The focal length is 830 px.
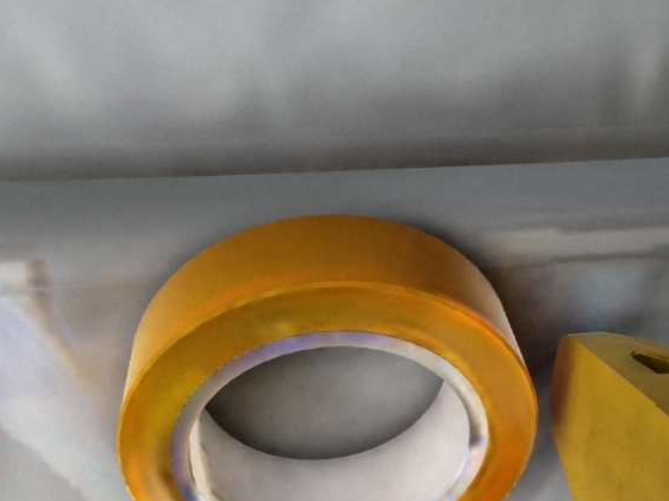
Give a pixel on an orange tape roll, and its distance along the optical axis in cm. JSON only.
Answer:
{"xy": [163, 431], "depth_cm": 9.2}

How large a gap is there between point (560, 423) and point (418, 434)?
19 millimetres

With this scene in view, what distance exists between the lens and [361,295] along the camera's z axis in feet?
0.272

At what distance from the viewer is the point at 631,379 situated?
0.083 m

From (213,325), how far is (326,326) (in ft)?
0.038

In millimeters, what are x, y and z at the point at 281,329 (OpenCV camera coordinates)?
(-5, 8, 85)

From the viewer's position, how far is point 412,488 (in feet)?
0.350

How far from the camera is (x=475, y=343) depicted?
3.46 inches

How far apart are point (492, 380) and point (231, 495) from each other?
37 mm

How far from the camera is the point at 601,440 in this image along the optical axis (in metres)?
0.090

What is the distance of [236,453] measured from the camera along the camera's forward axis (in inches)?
4.34

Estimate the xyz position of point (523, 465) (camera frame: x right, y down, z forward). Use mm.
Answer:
(22, 25, 100)

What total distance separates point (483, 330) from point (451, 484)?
2.4 centimetres

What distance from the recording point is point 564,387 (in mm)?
99

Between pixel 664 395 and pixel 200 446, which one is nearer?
pixel 664 395

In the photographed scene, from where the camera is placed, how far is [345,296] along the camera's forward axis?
8.3 cm
